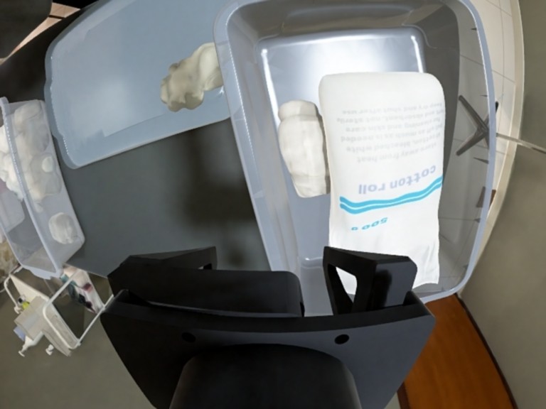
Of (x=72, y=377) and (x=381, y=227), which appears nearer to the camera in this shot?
(x=381, y=227)

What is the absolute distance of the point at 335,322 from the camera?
55 mm

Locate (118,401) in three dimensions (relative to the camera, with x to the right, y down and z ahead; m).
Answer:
(-0.707, 0.902, 0.647)

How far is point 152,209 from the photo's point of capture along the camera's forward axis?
38.0 cm

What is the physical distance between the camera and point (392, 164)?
225mm

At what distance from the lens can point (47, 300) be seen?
70.0 cm

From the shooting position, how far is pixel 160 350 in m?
0.055

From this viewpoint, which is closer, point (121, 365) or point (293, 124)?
point (293, 124)

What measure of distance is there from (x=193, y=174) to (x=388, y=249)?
0.973ft

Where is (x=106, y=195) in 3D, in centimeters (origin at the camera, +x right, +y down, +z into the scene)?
(-31.9, -1.7, 37.8)

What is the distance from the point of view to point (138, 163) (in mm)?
346

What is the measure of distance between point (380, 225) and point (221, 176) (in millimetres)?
231

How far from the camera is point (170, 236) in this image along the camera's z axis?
399mm

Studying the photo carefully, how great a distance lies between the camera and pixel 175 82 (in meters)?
0.255

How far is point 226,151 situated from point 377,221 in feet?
0.731

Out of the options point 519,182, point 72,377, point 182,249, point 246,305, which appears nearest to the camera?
point 246,305

